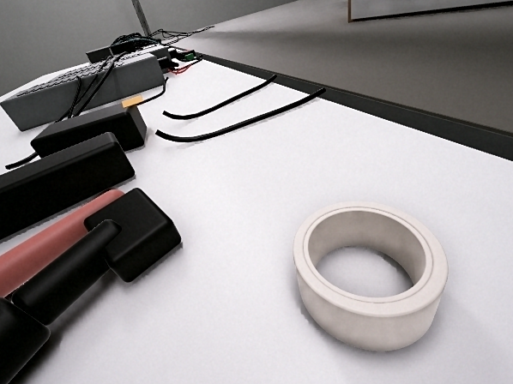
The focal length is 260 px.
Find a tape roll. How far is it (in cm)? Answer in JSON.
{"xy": [393, 325], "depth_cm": 6.3}
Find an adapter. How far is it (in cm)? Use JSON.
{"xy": [0, 196], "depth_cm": 15.2}
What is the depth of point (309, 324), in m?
0.08
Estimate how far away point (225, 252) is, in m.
0.12
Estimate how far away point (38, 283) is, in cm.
9.3
